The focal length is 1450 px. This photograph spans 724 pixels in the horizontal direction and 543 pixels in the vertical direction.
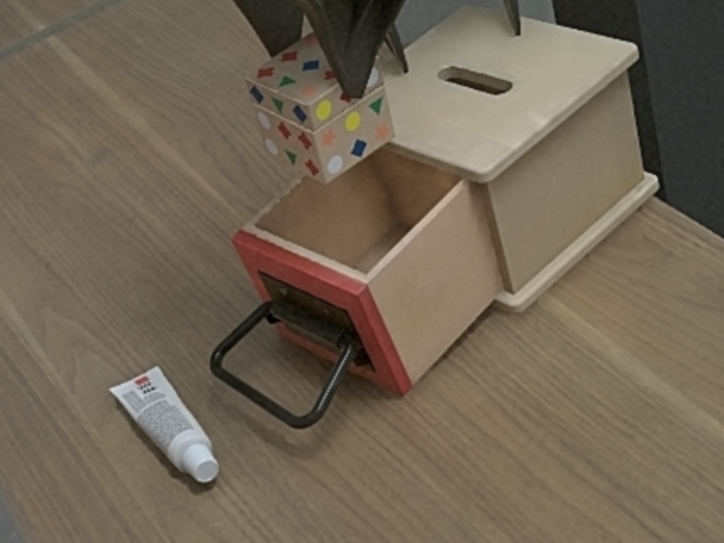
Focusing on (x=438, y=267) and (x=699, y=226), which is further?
(x=699, y=226)

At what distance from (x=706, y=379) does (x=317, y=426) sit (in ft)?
0.748

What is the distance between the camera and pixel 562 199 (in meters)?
0.911

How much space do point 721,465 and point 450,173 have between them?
245 mm

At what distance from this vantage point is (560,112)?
0.871m

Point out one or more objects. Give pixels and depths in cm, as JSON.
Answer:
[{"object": "wooden drawer", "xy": [370, 297], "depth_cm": 82.6}, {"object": "light wooden box", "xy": [541, 177], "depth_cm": 89.0}, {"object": "white tube", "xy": [141, 396], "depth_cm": 91.4}, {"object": "wooden puzzle cube", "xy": [294, 89], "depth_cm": 80.7}]

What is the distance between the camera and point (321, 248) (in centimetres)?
94.4

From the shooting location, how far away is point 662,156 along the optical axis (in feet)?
4.638

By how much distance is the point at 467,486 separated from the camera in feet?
2.643

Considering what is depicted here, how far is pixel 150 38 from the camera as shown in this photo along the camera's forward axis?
134.4 centimetres

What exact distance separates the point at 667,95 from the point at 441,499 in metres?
0.693

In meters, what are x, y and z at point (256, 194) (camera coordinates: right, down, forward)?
(-0.079, -0.058, 1.090)

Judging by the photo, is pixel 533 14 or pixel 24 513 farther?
pixel 533 14

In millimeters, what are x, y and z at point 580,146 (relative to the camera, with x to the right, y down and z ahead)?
(136, -78, 908)

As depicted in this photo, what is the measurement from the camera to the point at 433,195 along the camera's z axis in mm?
931

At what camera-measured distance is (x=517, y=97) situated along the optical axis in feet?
2.930

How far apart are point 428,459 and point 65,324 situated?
31.9 cm
